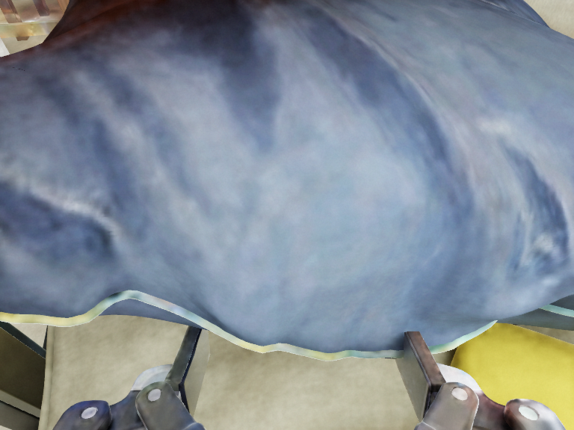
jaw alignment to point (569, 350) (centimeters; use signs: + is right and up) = 15, -3
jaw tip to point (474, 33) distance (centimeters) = 14
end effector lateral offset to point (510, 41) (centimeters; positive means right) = 8
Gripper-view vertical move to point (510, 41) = up
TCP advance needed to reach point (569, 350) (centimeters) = 1
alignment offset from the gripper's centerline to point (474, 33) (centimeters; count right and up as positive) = 7, 13
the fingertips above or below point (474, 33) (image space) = below
